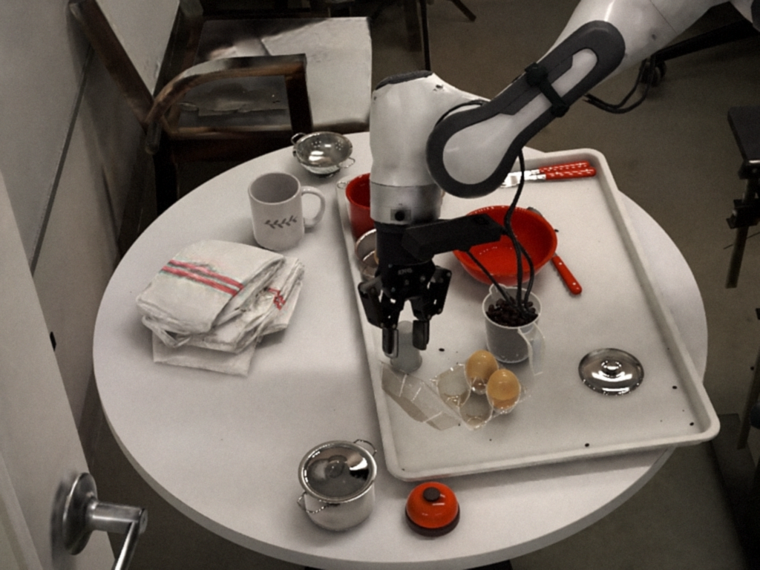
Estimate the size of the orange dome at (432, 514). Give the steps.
Actual size ≈ 7.0 cm
Edge pixels: (432, 481), (432, 537)
Size in pixels = 537 − 481 = 56 px
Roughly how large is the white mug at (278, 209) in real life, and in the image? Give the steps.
Actual size ≈ 12.0 cm
Edge pixels: (251, 214), (325, 203)
Size in pixels = √((325 − 251)² + (214 − 203)²) = 75 px
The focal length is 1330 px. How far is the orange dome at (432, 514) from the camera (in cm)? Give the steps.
Depth = focal length × actual size / size in pixels = 1330 × 7.0 / 56 = 166.2 cm
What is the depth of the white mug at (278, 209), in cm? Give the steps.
Depth = focal length × actual size / size in pixels = 1330 × 12.0 / 75 = 212.8 cm
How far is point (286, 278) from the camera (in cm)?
197.7
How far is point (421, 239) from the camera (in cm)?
155.6
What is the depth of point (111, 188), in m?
3.063
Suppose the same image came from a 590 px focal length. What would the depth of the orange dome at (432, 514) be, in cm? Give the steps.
Depth = focal length × actual size / size in pixels = 590 × 7.0 / 56 = 73.8 cm
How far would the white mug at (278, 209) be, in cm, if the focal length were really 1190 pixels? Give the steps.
Depth = focal length × actual size / size in pixels = 1190 × 12.0 / 75 = 190.4 cm
